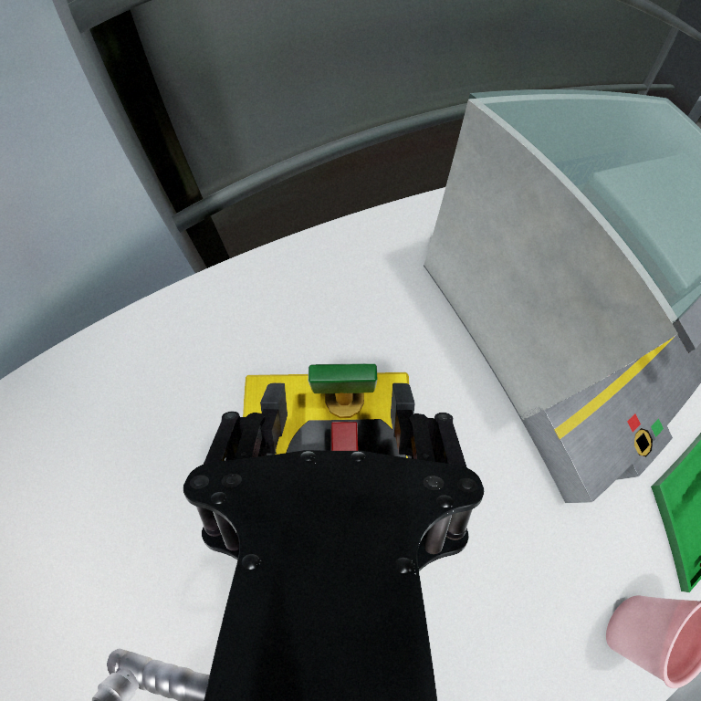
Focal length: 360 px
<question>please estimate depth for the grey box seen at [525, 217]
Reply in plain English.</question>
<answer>It's 161 mm away.</answer>
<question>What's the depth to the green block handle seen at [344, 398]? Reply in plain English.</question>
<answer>I'd estimate 203 mm.</answer>
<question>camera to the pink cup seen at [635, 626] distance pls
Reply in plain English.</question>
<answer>Looks like 149 mm.</answer>
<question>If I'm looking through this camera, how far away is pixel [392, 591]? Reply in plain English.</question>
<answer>Its depth is about 67 mm.</answer>
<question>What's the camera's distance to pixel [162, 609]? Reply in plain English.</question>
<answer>It's about 194 mm away.</answer>
